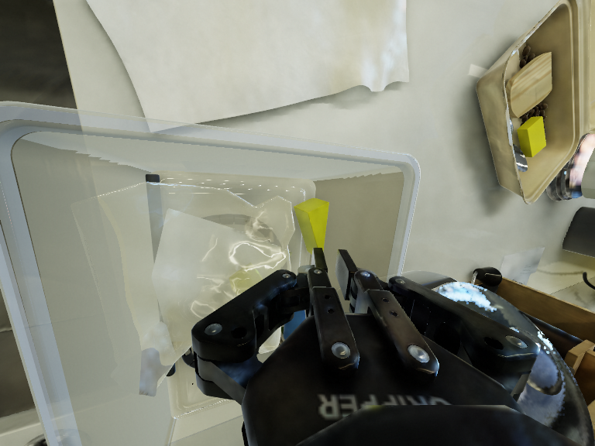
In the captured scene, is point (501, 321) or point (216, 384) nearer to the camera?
point (216, 384)

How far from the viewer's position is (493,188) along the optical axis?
364 mm

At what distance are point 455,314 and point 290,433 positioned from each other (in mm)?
85

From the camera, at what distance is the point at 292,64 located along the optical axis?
187 mm

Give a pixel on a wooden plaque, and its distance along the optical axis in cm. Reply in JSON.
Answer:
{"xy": [528, 83], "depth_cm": 29.8}

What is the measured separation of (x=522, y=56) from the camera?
0.305 m

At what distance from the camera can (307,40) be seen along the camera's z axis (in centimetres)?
18.8

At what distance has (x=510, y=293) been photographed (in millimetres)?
416

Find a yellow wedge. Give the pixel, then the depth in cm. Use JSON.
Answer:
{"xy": [312, 221], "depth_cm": 20.2}

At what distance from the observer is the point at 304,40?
0.614 feet

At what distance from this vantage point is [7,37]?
23.2cm

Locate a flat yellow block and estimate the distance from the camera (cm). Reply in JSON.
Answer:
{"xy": [534, 128], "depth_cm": 32.8}

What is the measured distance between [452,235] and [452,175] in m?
0.106

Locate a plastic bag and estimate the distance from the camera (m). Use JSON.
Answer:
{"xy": [163, 272], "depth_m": 0.160}

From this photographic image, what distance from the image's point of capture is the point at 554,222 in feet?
1.595

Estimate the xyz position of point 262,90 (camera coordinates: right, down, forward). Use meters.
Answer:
(-0.031, -0.116, 0.182)

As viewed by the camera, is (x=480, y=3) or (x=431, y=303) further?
(x=480, y=3)

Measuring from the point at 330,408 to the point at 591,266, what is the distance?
1.119 metres

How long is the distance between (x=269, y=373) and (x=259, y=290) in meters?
0.040

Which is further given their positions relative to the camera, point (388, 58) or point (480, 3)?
point (480, 3)

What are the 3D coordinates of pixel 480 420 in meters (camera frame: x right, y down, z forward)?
(0.029, 0.031, 0.033)
